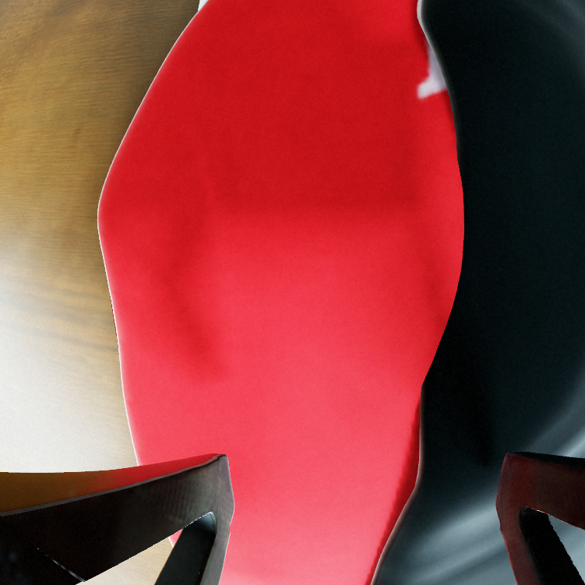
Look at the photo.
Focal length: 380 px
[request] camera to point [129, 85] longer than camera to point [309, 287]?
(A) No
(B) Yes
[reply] B
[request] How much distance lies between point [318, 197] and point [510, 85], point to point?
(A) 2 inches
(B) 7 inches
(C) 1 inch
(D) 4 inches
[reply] A
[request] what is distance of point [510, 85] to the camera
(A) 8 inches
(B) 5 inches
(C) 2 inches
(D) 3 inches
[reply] D
